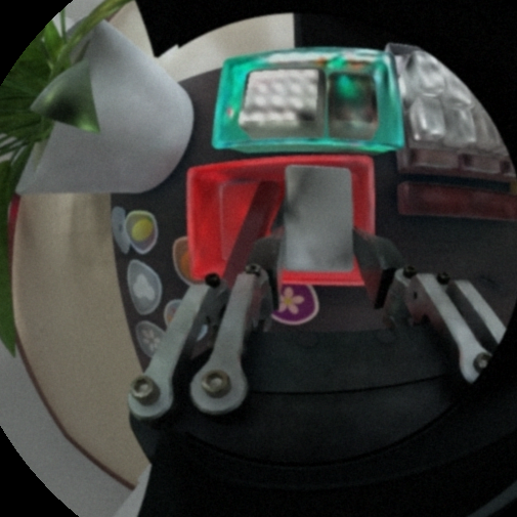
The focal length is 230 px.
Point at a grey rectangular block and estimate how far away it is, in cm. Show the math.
Position in the image: (330, 206)
Edges: (284, 218), (353, 218)
Size in pixels = 353 − 284 = 69 px
True size ≈ 4.0 cm
Distance from the camera = focal length × true size / size in pixels = 230 × 4.0 / 69 = 13.3 cm
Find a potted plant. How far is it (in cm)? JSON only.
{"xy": [119, 109], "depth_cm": 10.9}
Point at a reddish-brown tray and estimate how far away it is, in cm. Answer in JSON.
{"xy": [429, 165], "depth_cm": 15.0}
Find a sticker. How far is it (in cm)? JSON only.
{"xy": [145, 301], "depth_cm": 26.1}
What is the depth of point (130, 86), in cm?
10.8
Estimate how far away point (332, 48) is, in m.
0.131
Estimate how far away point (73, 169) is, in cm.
10.6
